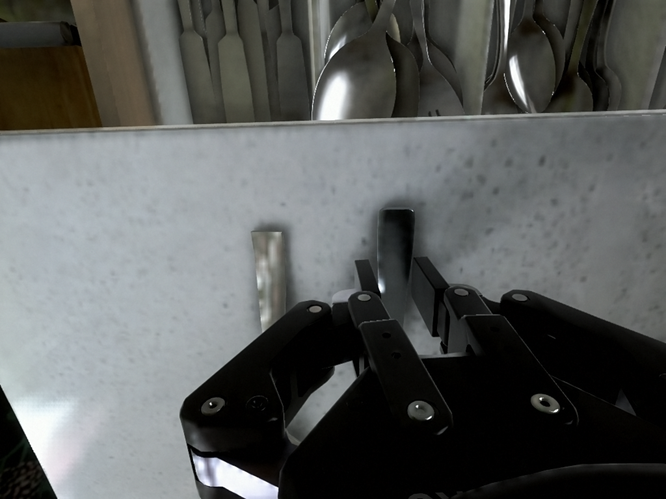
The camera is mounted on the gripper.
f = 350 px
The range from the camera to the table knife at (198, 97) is 0.29 m.
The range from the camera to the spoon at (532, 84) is 0.28 m.
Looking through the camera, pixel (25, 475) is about 0.53 m away.
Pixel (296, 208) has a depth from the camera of 0.17 m.
